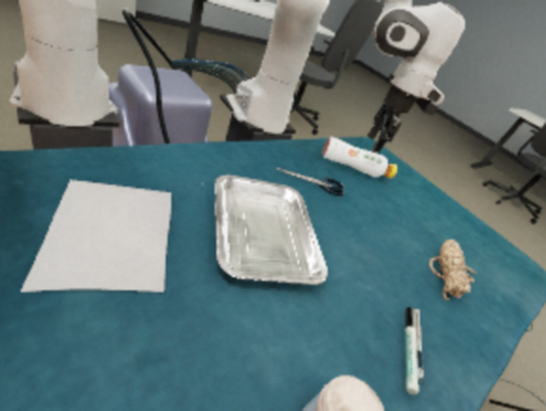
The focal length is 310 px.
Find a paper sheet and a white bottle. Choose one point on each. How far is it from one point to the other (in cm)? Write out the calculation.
Paper sheet: pixel (81, 234), depth ≈ 43.9 cm
White bottle: pixel (377, 161), depth ≈ 87.7 cm
Offset in the image plane ≈ 59.5 cm
Depth offset = 87.7 - 43.9 = 43.8 cm
Distance = sqrt(offset in the image plane^2 + depth offset^2) = sqrt(59.5^2 + 43.8^2) = 73.9 cm
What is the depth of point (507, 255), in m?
0.835
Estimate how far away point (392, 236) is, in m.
0.712
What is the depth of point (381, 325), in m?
0.504
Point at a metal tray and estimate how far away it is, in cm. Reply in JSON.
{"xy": [285, 251], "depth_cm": 55.3}
